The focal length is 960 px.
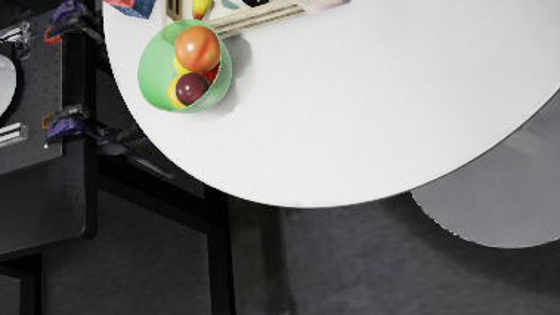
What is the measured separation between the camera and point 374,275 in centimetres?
244.7

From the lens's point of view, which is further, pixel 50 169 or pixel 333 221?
pixel 333 221

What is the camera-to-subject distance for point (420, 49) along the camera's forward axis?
1364 mm

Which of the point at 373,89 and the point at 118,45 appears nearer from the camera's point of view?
the point at 373,89

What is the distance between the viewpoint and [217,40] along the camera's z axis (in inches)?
56.42

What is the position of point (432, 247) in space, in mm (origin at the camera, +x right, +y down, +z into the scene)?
(378, 224, 2398)

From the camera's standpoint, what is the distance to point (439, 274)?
237.1 centimetres

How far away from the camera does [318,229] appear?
255.6 cm

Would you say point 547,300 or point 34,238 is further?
point 547,300

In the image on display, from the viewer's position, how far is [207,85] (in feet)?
4.677

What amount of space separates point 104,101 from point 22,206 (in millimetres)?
1333

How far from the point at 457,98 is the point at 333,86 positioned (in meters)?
0.192

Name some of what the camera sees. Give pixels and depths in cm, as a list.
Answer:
- orange fruit (189, 43): 141.6 cm

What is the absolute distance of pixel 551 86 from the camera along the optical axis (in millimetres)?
1260

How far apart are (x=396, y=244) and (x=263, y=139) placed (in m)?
1.078

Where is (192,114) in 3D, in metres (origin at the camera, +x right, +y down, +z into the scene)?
(-0.139, -0.068, 1.519)

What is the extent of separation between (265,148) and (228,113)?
9.5cm

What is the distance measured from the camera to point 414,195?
2444 mm
